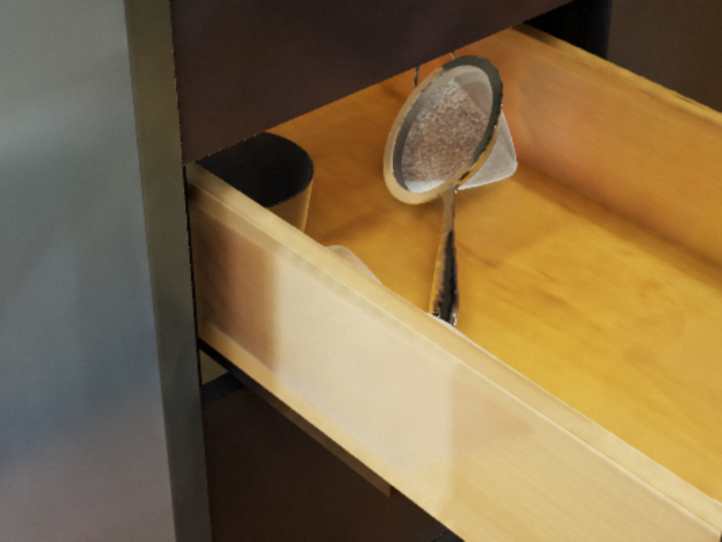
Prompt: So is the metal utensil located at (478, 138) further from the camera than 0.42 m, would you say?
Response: yes

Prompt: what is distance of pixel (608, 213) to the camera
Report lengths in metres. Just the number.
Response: 0.941

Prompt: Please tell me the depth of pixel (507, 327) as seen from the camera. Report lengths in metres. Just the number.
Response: 0.846

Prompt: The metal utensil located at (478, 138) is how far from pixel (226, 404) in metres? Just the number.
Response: 0.249

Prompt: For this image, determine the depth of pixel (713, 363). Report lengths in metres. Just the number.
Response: 0.821

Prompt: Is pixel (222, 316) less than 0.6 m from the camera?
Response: no

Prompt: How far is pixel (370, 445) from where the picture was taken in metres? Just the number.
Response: 0.766

